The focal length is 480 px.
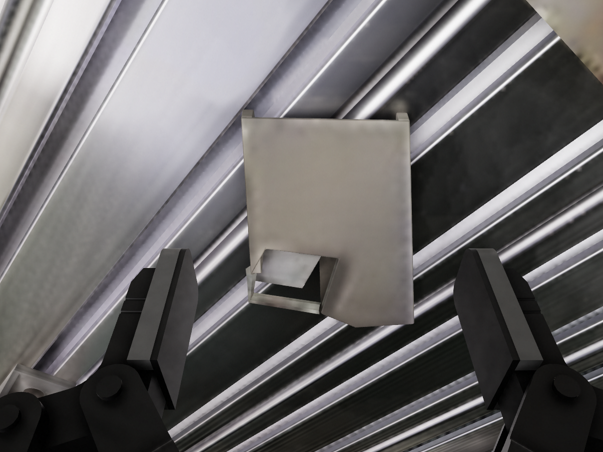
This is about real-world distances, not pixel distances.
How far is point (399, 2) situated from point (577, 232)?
0.339 ft

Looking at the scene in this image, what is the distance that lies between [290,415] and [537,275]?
157 mm

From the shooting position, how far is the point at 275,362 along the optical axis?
0.24 m

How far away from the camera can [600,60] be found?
0.12 metres

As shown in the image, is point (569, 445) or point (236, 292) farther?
point (236, 292)

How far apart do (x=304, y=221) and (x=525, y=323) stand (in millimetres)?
62

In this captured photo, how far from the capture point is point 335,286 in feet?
0.47

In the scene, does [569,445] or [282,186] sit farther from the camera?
[282,186]

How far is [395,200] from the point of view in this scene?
0.445 ft

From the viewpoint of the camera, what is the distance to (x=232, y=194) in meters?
0.15

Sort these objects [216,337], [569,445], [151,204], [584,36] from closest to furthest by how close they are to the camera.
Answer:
[569,445] < [584,36] < [151,204] < [216,337]

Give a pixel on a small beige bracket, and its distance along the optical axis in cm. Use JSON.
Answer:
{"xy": [306, 185], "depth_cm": 13.4}

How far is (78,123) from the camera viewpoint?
5.93 inches

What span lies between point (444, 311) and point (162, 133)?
128mm

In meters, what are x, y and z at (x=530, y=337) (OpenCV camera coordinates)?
(0.052, 0.025, 0.108)

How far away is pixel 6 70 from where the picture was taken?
12.9 cm

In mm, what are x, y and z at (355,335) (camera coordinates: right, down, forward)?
(23, 47, 206)

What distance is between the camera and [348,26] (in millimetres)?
129
